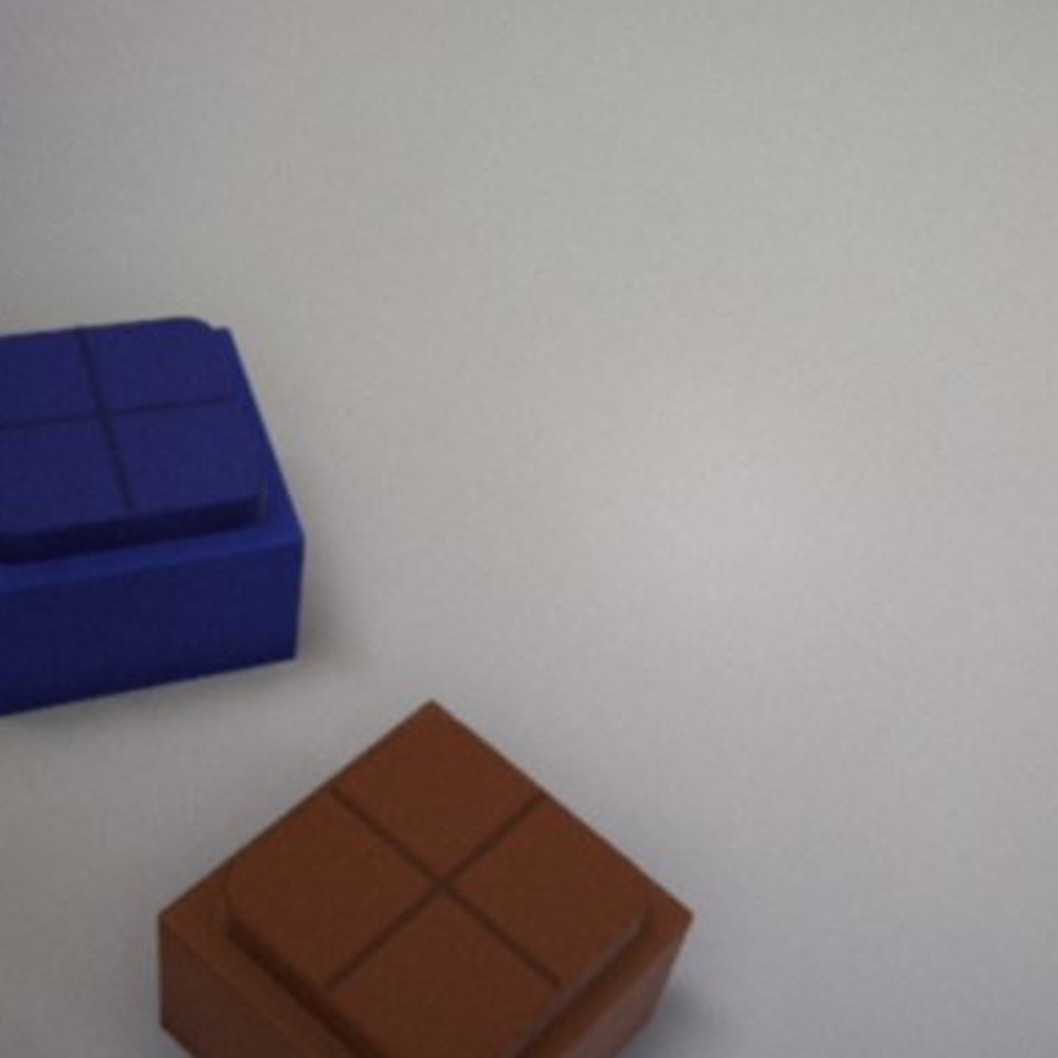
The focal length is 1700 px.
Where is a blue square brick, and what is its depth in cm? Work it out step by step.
Pixel: (106, 484)
Edge pixels: (79, 326), (150, 687)
Apparent size = sqrt((150 - 79)**2 + (687 - 326)**2) = 368 px
True size ~ 3.7 cm
Depth = focal length * true size / apparent size = 1700 * 3.7 / 368 = 17.1 cm
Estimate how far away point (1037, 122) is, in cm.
28.8
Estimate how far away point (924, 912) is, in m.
0.176
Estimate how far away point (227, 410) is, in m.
0.169
